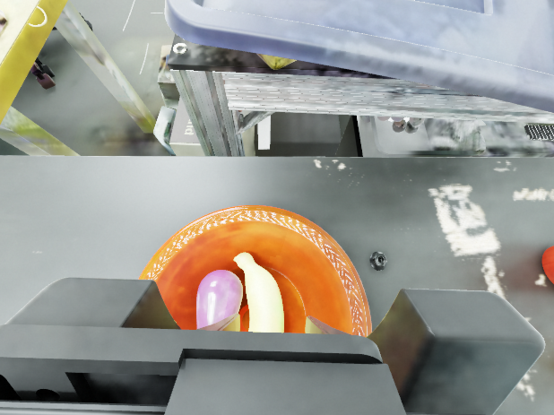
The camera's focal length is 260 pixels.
Checking the yellow banana toy at pixel 263,315 against the spot at pixel 424,177, the farther from the camera turns out to be the spot at pixel 424,177.
The estimated distance from the yellow banana toy at pixel 263,315 to the spot at pixel 469,187 is 10.2 inches.
From the viewpoint of this photo, the spot at pixel 376,274 is 9.8 inches away.
Depth comparison of the spot at pixel 416,264 and the spot at pixel 189,159: the farther is the spot at pixel 189,159.
The spot at pixel 350,230 appears at a camera distance of 10.4 inches.
